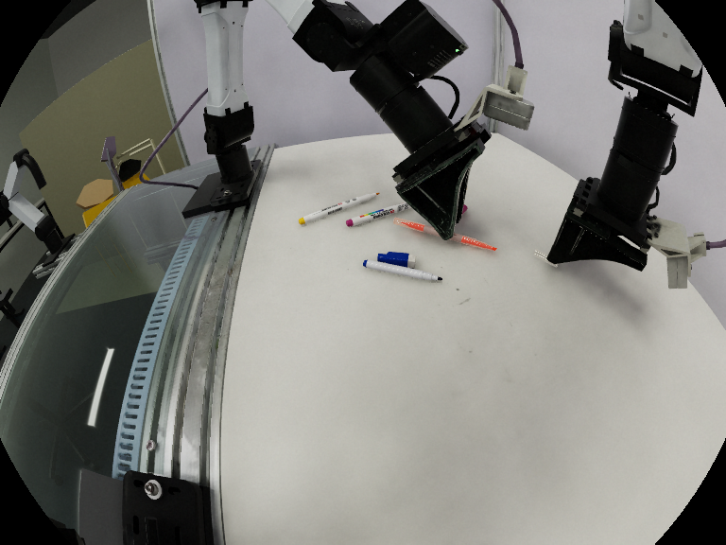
**How much more distant than the blue pen cap near x=406, y=262 is the white pen near x=376, y=215?**
3.1 inches

**The point at x=485, y=155 — depth?**
22.3 inches

**Camera-to-point at x=177, y=519 range?**
3.9 inches

**How far back from the lens is the point at x=446, y=432?**
6.6 inches

**How far from the camera would you say the point at x=199, y=414 is?**
7.3 inches

**Judging from the image, how far is the blue pen cap near x=406, y=262 from the point at x=199, y=414?**
9.8 inches

**Could you work out the distance between the white pen near x=376, y=215 and the point at x=629, y=434?**
15.2 inches

**Please determine how far apart the point at x=485, y=155 and the point at x=261, y=379 are.**
25.0 inches

